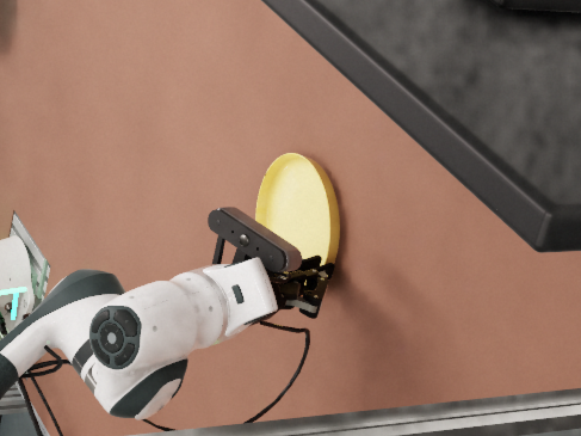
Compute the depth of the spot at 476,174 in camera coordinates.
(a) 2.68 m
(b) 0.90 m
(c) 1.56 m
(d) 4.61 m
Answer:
b
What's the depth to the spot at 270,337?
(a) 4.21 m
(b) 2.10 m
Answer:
b
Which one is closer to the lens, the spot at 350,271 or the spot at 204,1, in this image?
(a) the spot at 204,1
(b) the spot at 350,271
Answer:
b
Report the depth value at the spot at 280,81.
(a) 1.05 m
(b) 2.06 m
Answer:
b
